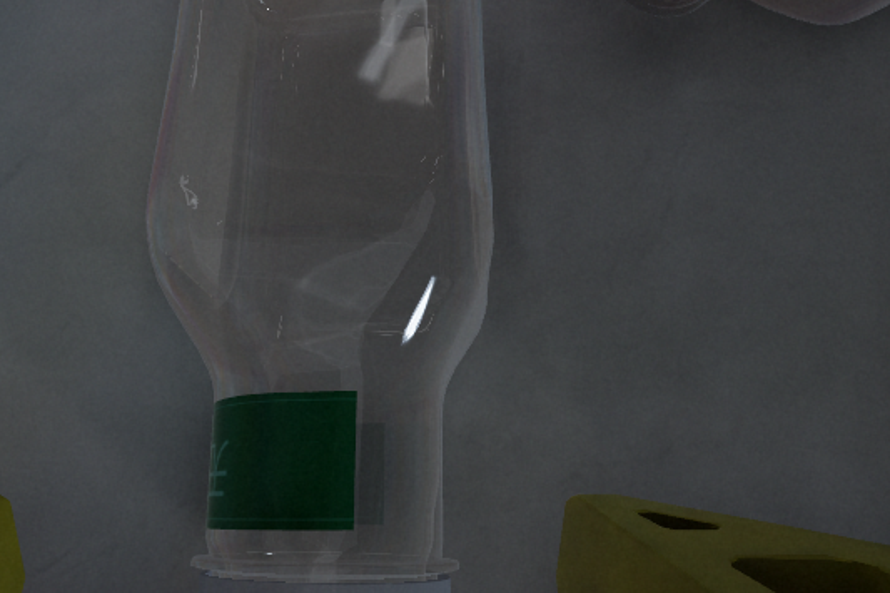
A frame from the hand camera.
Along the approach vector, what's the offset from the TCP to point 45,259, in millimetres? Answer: around 100 mm
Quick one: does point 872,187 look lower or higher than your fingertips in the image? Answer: higher
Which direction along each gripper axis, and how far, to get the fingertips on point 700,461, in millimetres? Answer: 74 mm right / 22 mm down / 49 mm forward
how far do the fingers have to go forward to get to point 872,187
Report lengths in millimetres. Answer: around 82 mm
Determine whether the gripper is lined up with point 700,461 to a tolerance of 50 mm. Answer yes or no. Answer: no
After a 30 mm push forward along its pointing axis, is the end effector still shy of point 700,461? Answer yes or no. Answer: yes
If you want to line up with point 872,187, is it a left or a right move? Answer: right
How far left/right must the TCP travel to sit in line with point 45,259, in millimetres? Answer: 72 mm left
